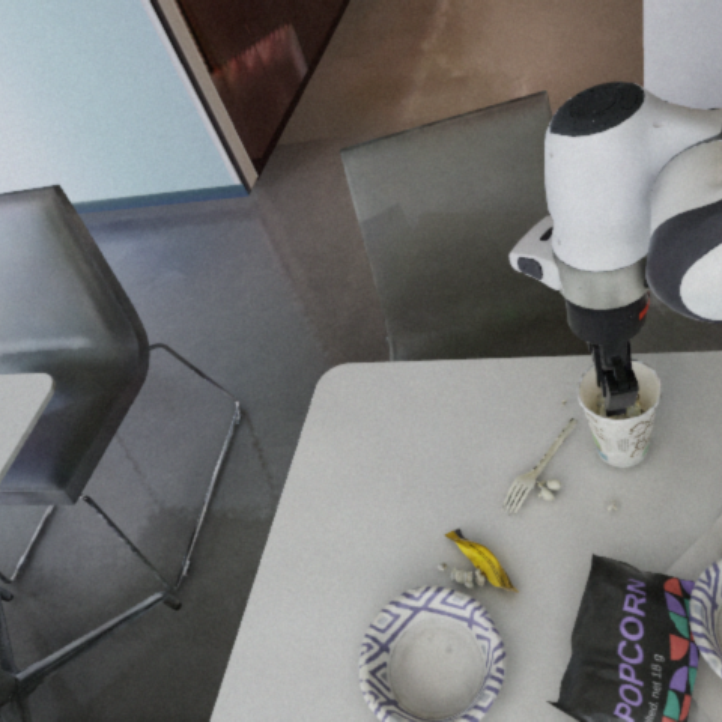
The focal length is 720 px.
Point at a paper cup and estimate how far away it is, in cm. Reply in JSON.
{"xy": [634, 436], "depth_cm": 79.1}
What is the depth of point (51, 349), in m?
1.804
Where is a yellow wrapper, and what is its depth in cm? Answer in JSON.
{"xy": [483, 561], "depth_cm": 80.7}
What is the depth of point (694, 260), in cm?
48.0
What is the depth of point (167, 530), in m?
1.893
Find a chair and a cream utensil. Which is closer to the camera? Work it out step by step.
Chair: at (5, 276), depth ≈ 170.3 cm
Cream utensil: at (527, 480), depth ≈ 85.6 cm
Compare the depths: 85.6 < 170.3
Closer to the camera: cream utensil
